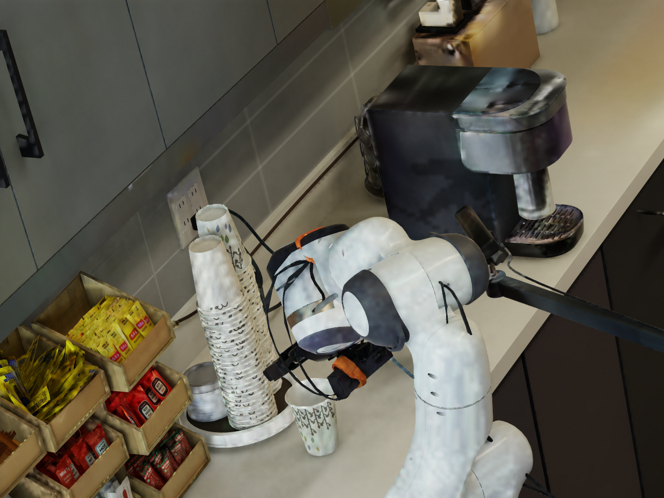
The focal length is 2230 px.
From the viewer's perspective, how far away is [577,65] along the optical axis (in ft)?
16.372

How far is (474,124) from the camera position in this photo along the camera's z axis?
13.630ft

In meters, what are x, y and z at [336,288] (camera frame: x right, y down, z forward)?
(0.007, 0.058, 3.274)

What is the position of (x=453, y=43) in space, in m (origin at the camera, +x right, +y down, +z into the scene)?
(0.261, -0.442, 4.786)

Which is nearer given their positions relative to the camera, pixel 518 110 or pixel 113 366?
pixel 113 366

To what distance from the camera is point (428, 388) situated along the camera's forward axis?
3.128 meters

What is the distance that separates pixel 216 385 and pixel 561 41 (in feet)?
5.052

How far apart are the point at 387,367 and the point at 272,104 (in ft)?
2.159

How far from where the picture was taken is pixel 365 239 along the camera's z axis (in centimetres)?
318.6

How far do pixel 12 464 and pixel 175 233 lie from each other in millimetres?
793

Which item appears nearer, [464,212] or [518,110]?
[464,212]

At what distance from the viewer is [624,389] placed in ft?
15.080

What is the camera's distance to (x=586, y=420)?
4.435 meters

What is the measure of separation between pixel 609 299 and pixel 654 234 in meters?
0.241

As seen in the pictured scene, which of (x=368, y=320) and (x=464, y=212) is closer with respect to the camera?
(x=368, y=320)

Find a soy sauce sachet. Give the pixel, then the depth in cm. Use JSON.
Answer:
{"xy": [146, 410], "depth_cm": 376.5}

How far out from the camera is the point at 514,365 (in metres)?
4.121

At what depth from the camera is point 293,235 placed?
4515 mm
